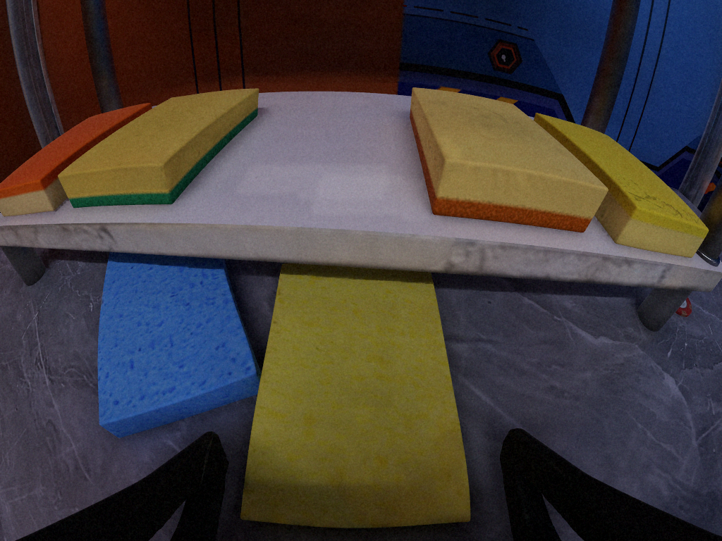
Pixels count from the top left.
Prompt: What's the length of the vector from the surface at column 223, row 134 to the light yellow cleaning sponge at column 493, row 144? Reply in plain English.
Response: A straight line from the surface at column 223, row 134 to the light yellow cleaning sponge at column 493, row 144 would be 0.130 m long.

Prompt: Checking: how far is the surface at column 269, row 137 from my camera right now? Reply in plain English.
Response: The range from the camera to the surface at column 269, row 137 is 0.162 m.

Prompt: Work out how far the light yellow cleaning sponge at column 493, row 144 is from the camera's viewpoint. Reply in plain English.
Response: The picture puts the light yellow cleaning sponge at column 493, row 144 at a depth of 0.111 m.

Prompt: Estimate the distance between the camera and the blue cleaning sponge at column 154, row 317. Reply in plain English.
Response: The distance between the lens and the blue cleaning sponge at column 154, row 317 is 0.131 m.

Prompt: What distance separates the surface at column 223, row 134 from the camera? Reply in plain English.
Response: The estimated depth of the surface at column 223, row 134 from the camera is 0.148 m.

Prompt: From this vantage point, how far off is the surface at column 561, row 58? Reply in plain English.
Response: In camera coordinates, the surface at column 561, row 58 has a depth of 0.307 m.

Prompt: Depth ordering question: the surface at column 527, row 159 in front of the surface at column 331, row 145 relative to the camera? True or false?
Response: True.

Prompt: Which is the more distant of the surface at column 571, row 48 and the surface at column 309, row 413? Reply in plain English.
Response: Out of the surface at column 571, row 48 and the surface at column 309, row 413, the one further from the camera is the surface at column 571, row 48.

